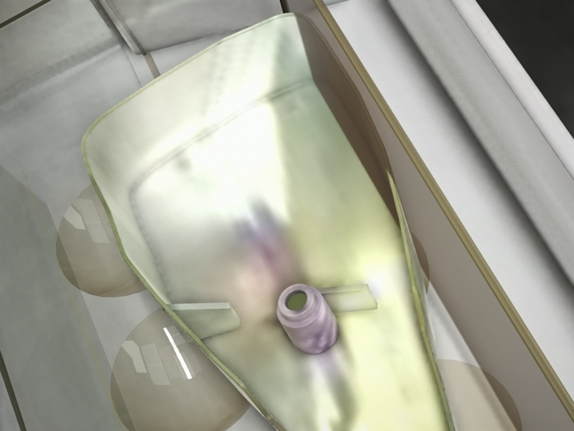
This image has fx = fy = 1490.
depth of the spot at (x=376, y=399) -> 0.365 meters
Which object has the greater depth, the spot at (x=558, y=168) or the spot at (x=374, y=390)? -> The spot at (x=374, y=390)
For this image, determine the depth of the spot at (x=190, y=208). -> 0.413 meters
